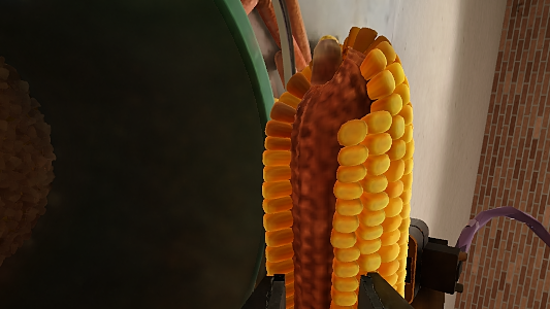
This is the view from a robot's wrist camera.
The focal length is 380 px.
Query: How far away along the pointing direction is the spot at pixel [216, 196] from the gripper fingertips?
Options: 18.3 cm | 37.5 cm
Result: 18.3 cm
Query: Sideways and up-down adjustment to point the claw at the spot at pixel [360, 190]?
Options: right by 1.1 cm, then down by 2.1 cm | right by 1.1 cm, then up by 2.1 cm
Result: right by 1.1 cm, then up by 2.1 cm
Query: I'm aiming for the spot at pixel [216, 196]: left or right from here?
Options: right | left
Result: left
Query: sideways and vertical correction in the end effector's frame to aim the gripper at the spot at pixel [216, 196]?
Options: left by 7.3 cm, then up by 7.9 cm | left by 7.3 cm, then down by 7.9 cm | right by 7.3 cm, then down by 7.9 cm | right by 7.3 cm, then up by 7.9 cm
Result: left by 7.3 cm, then down by 7.9 cm
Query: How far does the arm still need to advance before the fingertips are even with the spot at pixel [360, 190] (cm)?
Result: 1.8 cm
